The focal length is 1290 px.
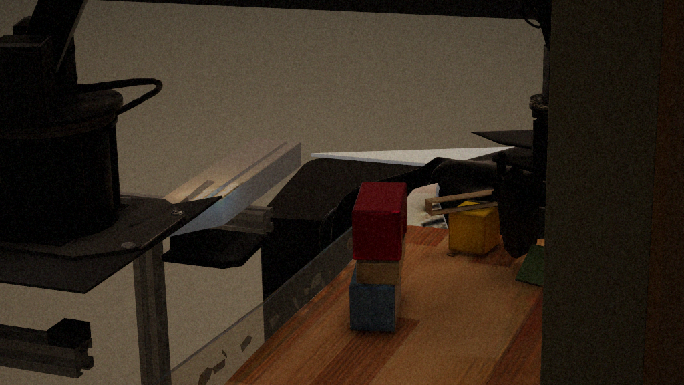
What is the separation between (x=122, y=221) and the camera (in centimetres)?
84.0

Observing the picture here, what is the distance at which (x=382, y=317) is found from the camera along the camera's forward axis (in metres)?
0.771

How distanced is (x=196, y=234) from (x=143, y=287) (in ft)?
0.609

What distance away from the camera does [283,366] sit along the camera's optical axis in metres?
0.732

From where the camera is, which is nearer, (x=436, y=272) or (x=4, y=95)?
(x=4, y=95)

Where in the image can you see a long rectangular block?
(459, 209)

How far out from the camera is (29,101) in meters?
0.764

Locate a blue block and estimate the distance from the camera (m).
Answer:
(371, 302), 0.768 m

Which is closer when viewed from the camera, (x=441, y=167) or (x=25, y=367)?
(x=25, y=367)

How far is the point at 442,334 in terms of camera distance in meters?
0.771

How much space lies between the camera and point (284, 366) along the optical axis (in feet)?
2.401

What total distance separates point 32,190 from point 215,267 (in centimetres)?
15.4

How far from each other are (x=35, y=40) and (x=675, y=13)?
1.422 feet

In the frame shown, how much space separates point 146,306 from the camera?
111.8 centimetres

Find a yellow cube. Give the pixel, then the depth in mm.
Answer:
(483, 234), 892 mm

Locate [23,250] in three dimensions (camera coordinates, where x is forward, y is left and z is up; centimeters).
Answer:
(79.3, 19.6, -3.6)

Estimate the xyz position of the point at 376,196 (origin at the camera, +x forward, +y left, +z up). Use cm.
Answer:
(78.1, -2.1, -0.3)

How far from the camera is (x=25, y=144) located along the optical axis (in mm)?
780

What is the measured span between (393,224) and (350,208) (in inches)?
13.64

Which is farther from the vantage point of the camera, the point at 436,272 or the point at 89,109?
the point at 436,272
